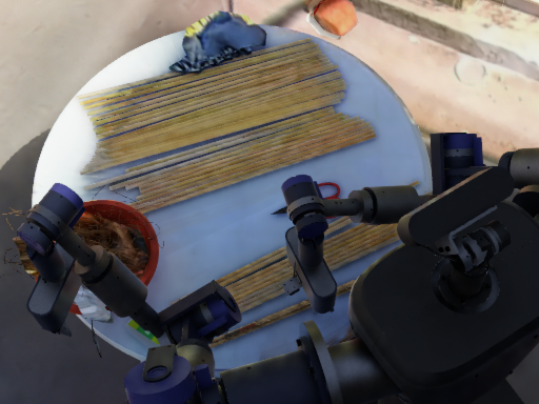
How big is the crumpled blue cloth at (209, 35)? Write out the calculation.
Physical size ≈ 19.0 cm
Edge pixels: (182, 43), (255, 24)
Apparent size = √((255 - 182)² + (43 - 24)²) = 75 px
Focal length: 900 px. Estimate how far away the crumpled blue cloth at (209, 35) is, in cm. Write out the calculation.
Depth = focal length × physical size / apparent size = 900 × 19.0 / 75 = 228.0 cm
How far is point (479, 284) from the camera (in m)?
1.190
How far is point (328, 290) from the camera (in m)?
1.686
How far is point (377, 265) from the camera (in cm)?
125.0
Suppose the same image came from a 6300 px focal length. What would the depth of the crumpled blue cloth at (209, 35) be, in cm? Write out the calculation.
Depth = focal length × physical size / apparent size = 6300 × 19.0 / 75 = 1596.0 cm
